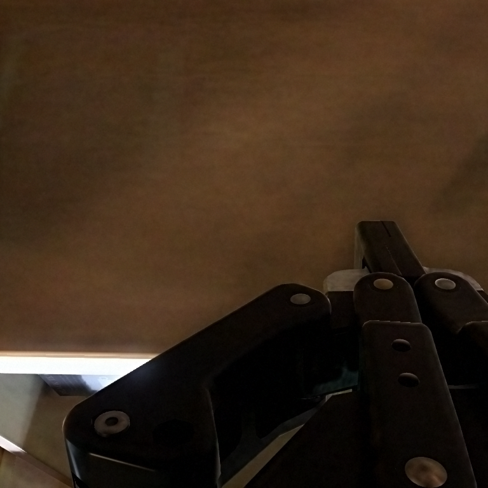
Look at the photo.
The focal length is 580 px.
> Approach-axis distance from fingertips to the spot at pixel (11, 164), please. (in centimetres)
Around 4.4 cm to go.
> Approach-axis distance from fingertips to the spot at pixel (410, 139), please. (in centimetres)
Around 5.1 cm to go.
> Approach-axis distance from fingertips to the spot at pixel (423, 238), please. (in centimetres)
Around 1.7 cm to go.
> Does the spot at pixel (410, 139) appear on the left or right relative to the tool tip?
Right for the spot at pixel (410, 139).
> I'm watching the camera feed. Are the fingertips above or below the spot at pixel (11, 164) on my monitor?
The fingertips appear below the spot at pixel (11, 164) in the frame.
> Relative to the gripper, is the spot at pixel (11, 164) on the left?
yes
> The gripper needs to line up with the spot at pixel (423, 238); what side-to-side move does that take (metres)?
Approximately 0.020 m to the right.
